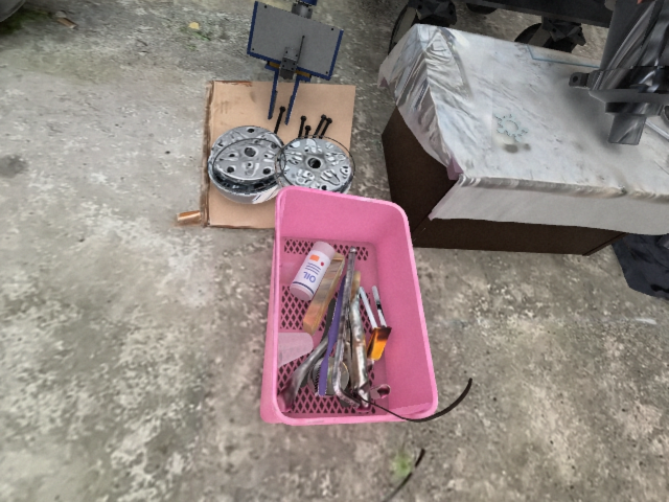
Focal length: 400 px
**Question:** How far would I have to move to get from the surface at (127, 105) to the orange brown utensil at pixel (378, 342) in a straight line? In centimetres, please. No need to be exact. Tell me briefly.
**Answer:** approx 61 centimetres

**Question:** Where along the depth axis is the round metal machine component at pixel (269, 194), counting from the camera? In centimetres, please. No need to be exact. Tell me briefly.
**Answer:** It's 66 centimetres away.

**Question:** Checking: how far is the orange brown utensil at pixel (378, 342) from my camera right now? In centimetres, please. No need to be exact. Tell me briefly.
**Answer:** Approximately 61 centimetres.

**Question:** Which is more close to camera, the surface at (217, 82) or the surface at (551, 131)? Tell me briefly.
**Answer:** Should be the surface at (551, 131).

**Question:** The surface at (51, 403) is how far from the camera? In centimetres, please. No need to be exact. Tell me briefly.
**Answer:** I'd say 50 centimetres.

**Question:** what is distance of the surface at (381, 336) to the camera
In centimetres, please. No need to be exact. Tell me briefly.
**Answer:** It's about 61 centimetres away.

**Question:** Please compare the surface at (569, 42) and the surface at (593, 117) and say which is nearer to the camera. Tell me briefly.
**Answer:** I'd say the surface at (593, 117).

